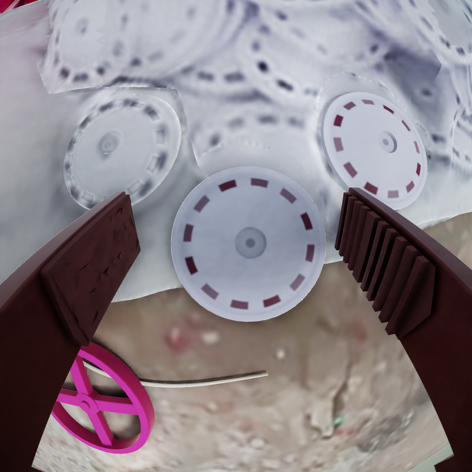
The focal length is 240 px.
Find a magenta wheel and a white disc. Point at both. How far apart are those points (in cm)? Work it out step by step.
Magenta wheel: at (106, 439), depth ≈ 7.8 cm
White disc: at (221, 249), depth ≈ 7.5 cm
Difference in the image plane ≈ 11.2 cm
Depth difference = 7.8 - 7.5 = 0.3 cm
Straight-line distance = sqrt(difference in the image plane^2 + depth difference^2) = sqrt(11.2^2 + 0.3^2) = 11.2 cm
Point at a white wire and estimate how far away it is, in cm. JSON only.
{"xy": [194, 384], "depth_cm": 8.4}
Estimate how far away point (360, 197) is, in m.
0.065
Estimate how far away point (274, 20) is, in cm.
6.3
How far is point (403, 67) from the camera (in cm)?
7.9
